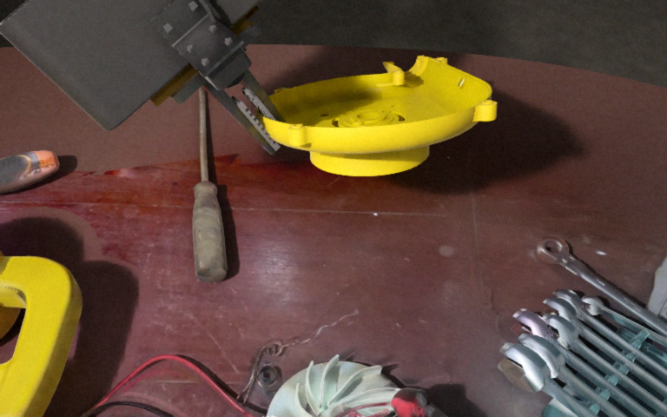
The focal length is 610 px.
depth from camera for the yellow fan housing at column 412, row 105
A) 1289 millimeters
B) 451 millimeters
C) 762 millimeters
Answer: B)
In this picture, how far from the camera is the loose wrench at column 656, row 322?
A) 450 millimeters
B) 280 millimeters
C) 723 millimeters
D) 1161 millimeters
Answer: A)
is the surface at column 123, row 401 closer than 800 millimeters to the camera
A) No
B) Yes
Answer: B)
how much behind the grey handled screwdriver at column 210, row 267 is the surface at column 512, row 35
A) 896 millimeters
B) 1486 millimeters
Answer: B)
How far away does the surface at column 490, row 35 sit from the point where this was shot?
A) 3227 millimeters
B) 1940 millimeters
Answer: B)
Hey, which is nearer the camera, the surface at column 362, row 225 or the surface at column 528, row 18?
A) the surface at column 528, row 18
B) the surface at column 362, row 225
Answer: B)
How long would a straight line from the surface at column 528, row 18 to the grey handled screwdriver at column 210, row 267 be?
A) 1162 millimeters
B) 1838 millimeters
Answer: B)
Say the depth of the surface at column 346, row 30.
A) 1910 millimeters
B) 4031 millimeters
C) 905 millimeters
Answer: A)
